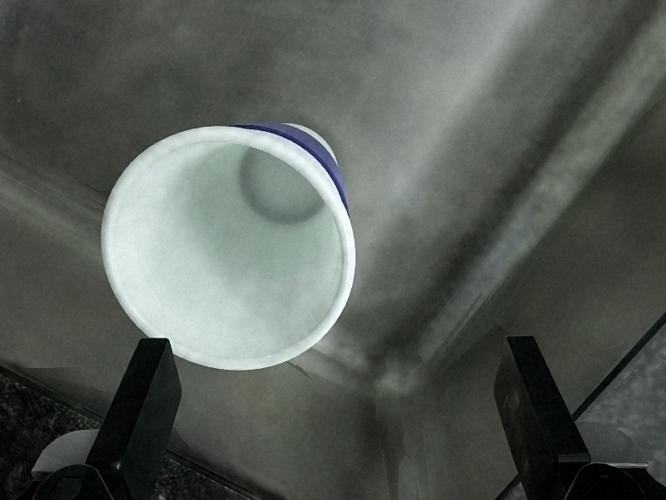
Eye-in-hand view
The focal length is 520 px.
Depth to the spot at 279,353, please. ~7.8 inches
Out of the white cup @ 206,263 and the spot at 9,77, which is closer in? the white cup @ 206,263
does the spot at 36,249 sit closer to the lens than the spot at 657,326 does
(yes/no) no
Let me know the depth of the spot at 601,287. ~9.5 inches
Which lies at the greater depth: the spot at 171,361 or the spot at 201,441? the spot at 201,441
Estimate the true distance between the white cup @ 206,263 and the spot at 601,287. ~7.3 inches
